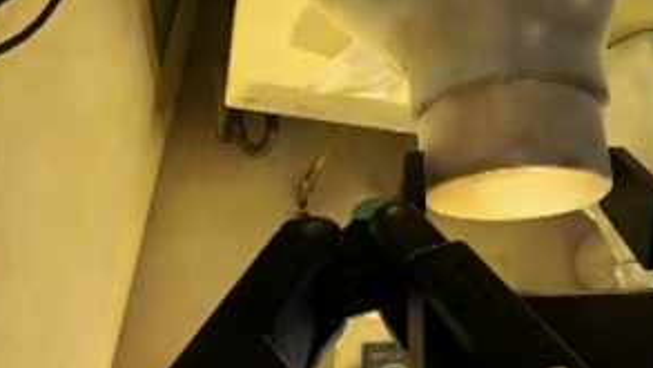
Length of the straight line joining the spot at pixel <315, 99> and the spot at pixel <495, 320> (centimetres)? My estimate is 65.1 centimetres.
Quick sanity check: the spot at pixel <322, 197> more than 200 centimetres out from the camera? no
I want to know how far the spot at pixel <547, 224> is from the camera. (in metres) Depth: 1.077 metres.
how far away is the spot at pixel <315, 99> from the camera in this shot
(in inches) The camera is 27.9 inches from the spot at pixel <315, 99>.
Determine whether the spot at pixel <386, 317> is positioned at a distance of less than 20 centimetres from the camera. yes
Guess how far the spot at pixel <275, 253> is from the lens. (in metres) Maybe 0.108 metres.
